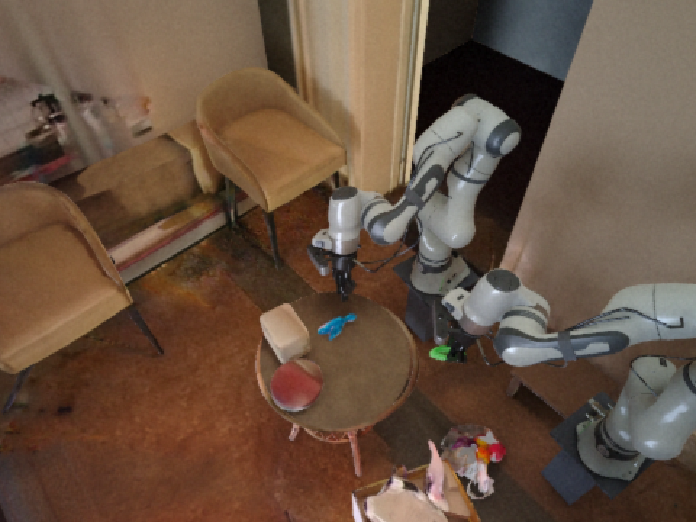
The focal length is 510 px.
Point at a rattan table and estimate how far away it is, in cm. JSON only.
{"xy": [370, 390], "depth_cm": 147.7}
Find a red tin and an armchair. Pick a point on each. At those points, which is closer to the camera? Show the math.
Red tin: at (302, 387), depth ≈ 143.5 cm
Armchair: at (268, 141), depth ≈ 222.1 cm
Compare the depths: 143.5 < 222.1
Answer: red tin
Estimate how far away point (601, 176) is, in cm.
145.6
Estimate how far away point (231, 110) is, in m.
2.30
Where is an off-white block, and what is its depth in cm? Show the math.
Position in the image: (292, 331)
Edge pixels: (272, 309), (299, 356)
Span in pixels = √((299 − 272)² + (356 − 309)²) = 54 px
Physical span ≈ 16.1 cm
Distance = focal length × physical span / span in pixels = 510 × 16.1 / 54 = 152.1 cm
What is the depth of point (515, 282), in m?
1.12
